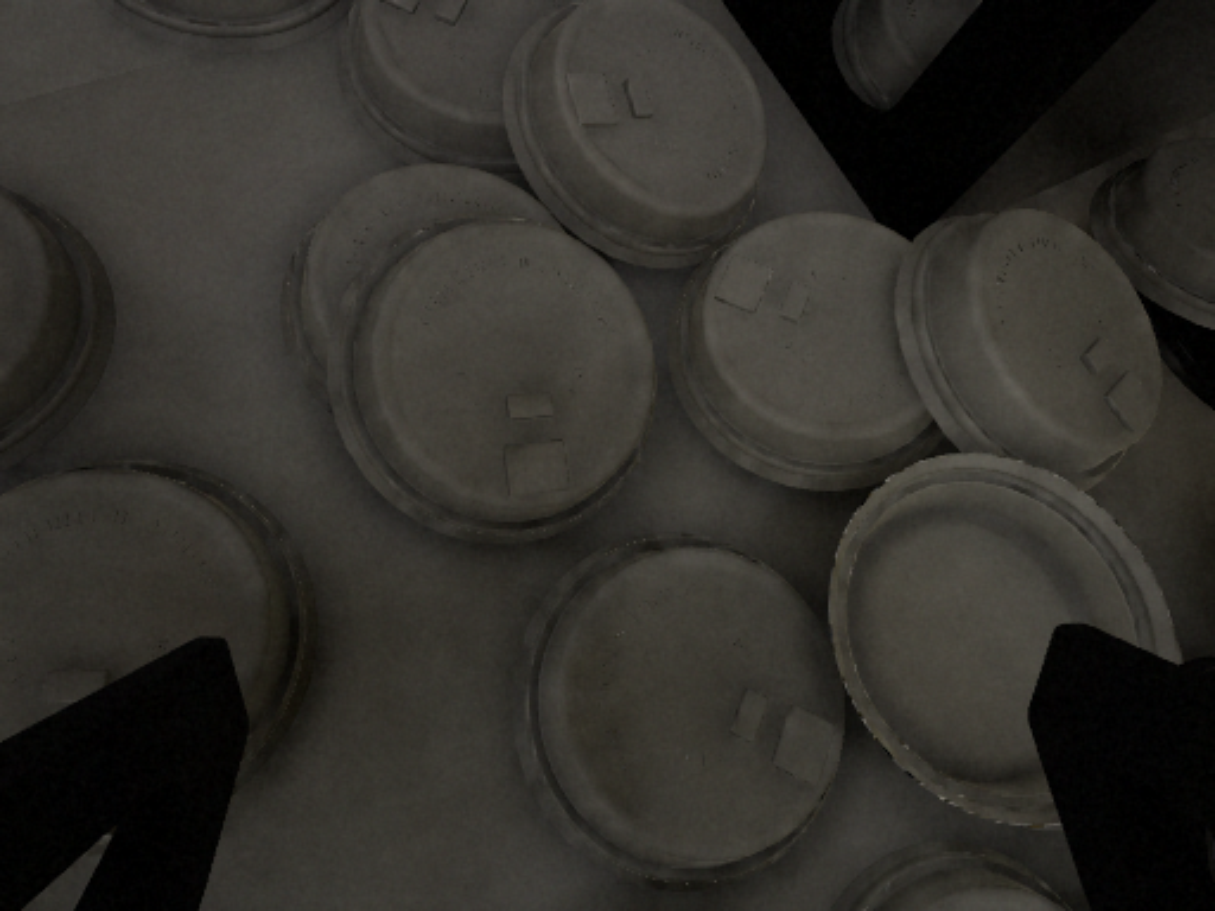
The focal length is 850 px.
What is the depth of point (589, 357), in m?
0.206
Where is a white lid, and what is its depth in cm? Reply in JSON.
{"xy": [658, 739], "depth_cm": 18.8}
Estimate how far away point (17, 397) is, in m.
0.188
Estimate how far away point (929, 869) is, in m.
0.203
